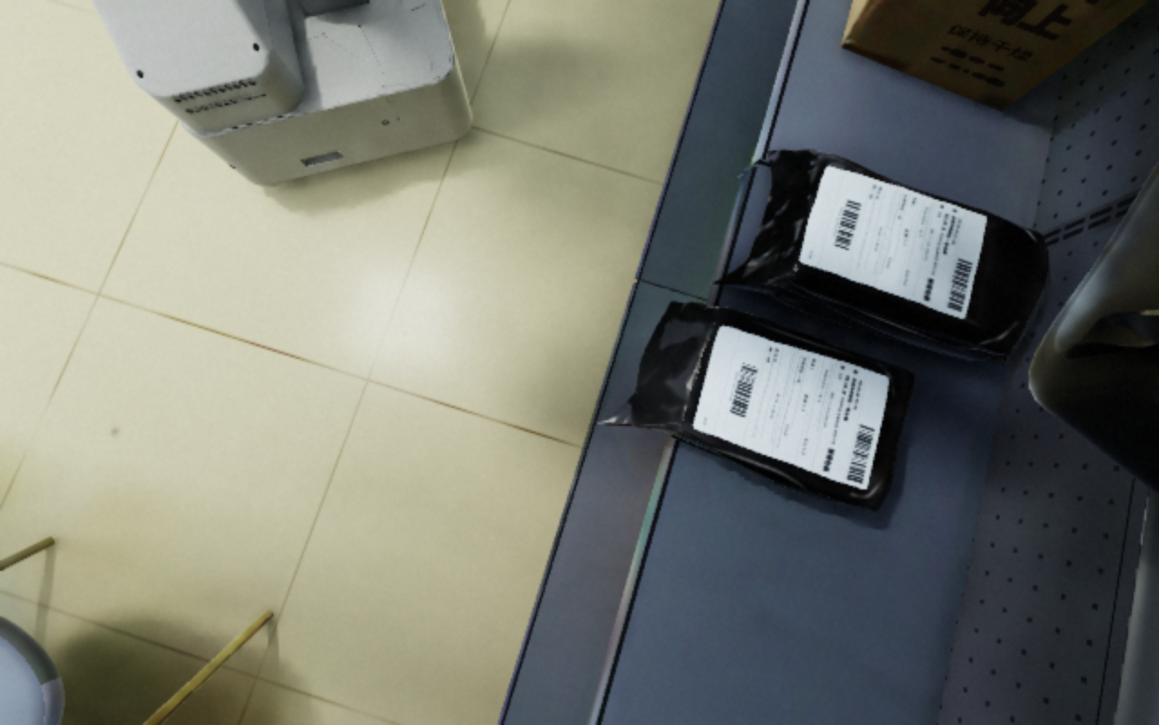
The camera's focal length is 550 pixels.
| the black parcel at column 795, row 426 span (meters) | 0.228 |
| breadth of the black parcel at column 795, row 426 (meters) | 0.127 |
